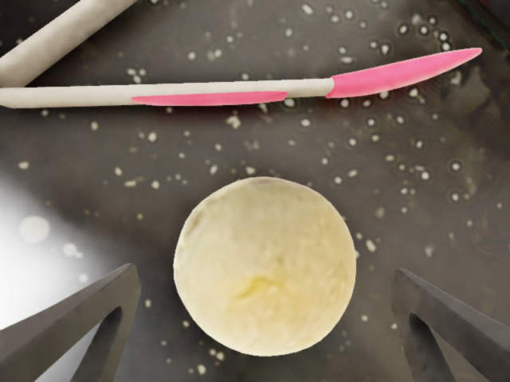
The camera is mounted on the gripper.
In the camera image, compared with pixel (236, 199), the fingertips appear lower.
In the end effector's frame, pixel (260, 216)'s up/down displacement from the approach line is 22 mm up.
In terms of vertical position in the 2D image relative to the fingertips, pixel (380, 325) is further down.
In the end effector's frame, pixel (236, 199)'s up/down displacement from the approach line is 25 mm up.
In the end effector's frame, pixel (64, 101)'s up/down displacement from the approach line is 53 mm up.
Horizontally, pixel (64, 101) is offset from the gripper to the left.
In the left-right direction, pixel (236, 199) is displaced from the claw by 11 mm to the left.
